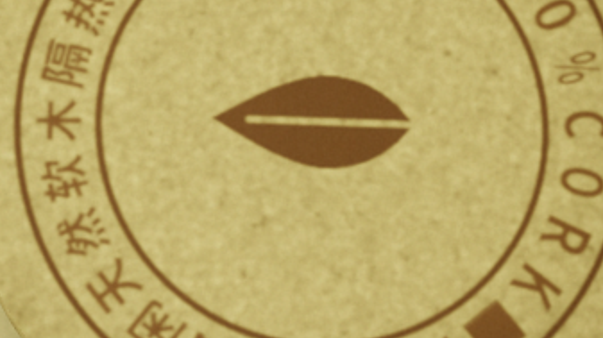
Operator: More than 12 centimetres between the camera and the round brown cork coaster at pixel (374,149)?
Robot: Yes.
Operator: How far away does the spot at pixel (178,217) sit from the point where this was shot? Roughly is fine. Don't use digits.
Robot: Eighteen centimetres.
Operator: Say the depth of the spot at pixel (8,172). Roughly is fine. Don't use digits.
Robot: Eighteen centimetres.
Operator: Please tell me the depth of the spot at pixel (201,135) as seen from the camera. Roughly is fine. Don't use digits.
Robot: Nineteen centimetres.
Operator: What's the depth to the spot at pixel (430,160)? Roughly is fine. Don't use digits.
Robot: Nineteen centimetres.
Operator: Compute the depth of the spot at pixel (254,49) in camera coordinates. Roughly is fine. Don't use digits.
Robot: Nineteen centimetres.
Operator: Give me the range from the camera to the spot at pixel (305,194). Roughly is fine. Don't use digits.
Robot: Nineteen centimetres.
